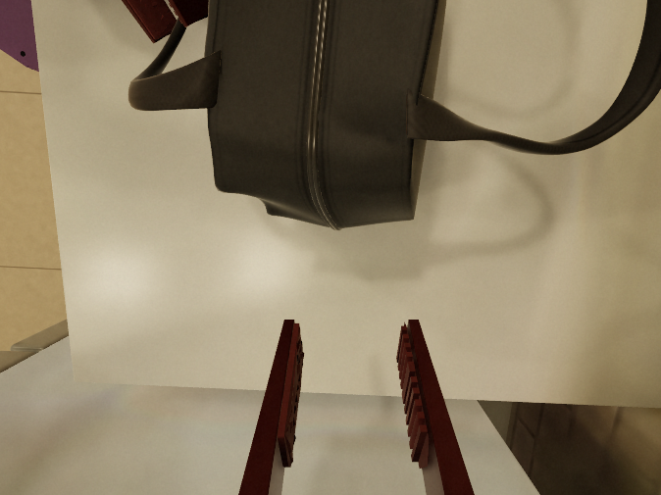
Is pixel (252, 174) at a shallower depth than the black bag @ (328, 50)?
Nope
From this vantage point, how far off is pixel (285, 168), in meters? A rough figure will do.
About 0.16 meters
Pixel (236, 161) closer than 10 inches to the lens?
Yep
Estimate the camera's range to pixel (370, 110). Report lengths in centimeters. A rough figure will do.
About 15 centimeters
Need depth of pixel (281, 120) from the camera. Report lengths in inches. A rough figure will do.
About 6 inches
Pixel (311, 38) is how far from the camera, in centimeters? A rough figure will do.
About 14 centimeters
